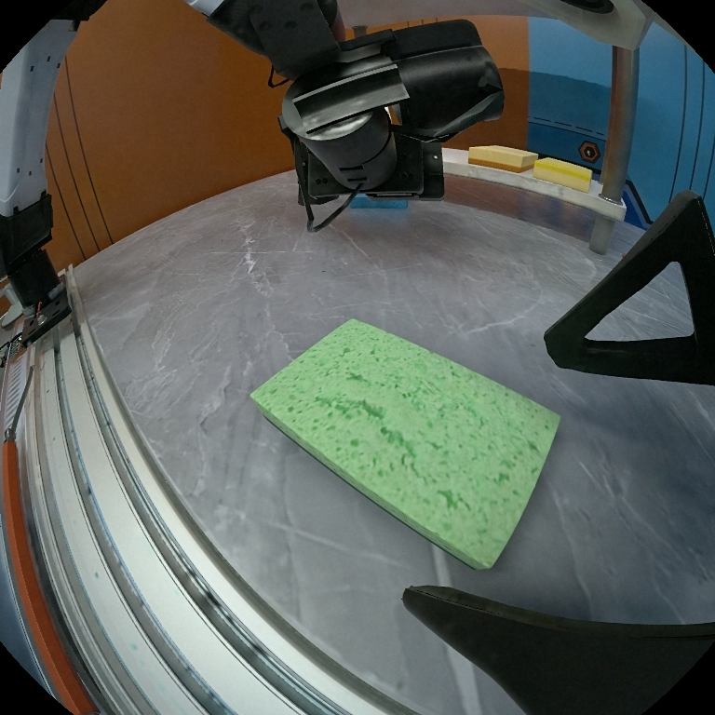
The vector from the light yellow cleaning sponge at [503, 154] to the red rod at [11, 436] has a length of 20.9 in.
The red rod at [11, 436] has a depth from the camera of 4.7 in.
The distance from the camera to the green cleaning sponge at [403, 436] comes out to 4.4 in.
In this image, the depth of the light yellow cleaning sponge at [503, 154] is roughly 11.2 in.
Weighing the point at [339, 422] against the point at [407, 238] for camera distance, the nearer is the point at [339, 422].
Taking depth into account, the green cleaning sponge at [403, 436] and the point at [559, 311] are 6.5 in apart.
